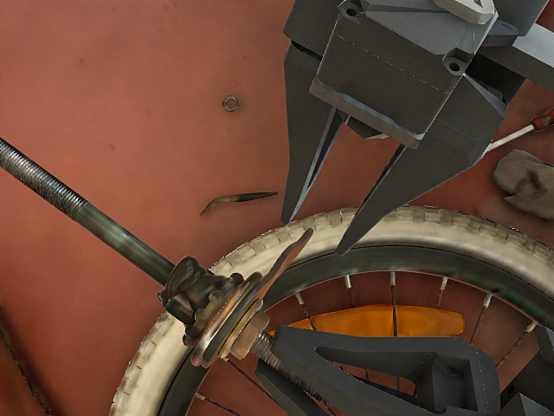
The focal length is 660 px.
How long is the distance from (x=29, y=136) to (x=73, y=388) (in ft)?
0.627

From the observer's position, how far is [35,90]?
0.507 meters

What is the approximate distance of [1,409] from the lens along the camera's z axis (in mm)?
469

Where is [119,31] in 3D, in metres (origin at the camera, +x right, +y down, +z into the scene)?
(-0.123, -0.137, 0.511)

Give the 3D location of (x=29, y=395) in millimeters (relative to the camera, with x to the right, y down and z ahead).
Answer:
(-177, 134, 469)

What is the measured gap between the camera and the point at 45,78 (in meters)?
0.508

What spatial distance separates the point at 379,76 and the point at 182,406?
0.343m

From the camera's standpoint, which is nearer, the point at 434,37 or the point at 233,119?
the point at 434,37

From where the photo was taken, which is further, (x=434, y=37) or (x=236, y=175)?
(x=236, y=175)

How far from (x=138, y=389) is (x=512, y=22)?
32.3 cm

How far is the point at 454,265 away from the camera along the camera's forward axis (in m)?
0.422

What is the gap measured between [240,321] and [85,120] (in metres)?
0.320

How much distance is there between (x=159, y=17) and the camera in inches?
20.10

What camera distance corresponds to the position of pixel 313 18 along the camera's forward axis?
0.192 meters

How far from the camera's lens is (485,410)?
22.3cm

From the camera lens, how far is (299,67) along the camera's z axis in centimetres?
20.0

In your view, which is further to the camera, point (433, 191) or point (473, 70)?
point (433, 191)
